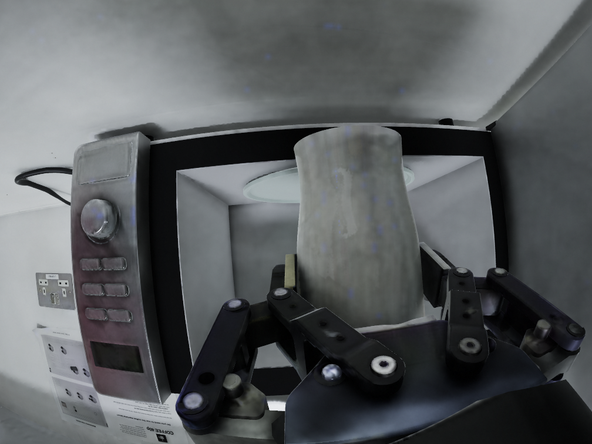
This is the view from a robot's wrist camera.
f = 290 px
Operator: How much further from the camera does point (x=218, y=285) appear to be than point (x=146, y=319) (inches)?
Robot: 5.8 in
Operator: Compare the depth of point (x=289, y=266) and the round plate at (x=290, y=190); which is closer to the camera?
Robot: point (x=289, y=266)
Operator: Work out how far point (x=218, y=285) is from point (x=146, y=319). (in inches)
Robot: 5.9 in
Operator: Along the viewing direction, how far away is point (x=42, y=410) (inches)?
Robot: 18.5 in
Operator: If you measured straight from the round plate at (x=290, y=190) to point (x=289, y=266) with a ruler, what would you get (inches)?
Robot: 8.8 in
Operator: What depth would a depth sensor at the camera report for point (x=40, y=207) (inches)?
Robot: 20.0 in
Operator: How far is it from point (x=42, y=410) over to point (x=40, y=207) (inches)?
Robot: 24.0 in
